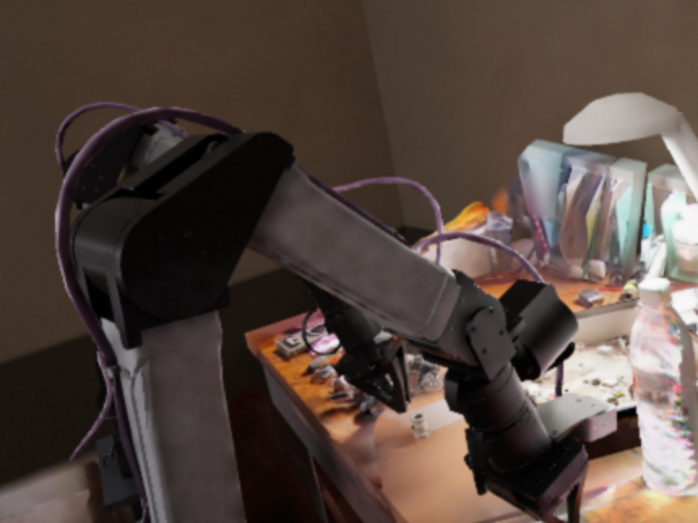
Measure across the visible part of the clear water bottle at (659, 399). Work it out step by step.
Physical size ≈ 6.0 cm
Edge pixels: (636, 402), (697, 395)
Size in the image = sqrt((697 - 636)^2 + (402 - 395)^2) = 61 px
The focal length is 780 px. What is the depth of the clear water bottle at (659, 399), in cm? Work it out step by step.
Depth = focal length * physical size / size in the image = 780 * 6.0 / 61 = 76.7 cm
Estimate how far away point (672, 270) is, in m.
1.379
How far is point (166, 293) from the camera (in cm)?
42.2
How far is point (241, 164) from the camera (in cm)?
44.1
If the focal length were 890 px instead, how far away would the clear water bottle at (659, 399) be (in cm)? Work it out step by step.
Depth = focal length * physical size / size in the image = 890 * 6.0 / 61 = 87.5 cm
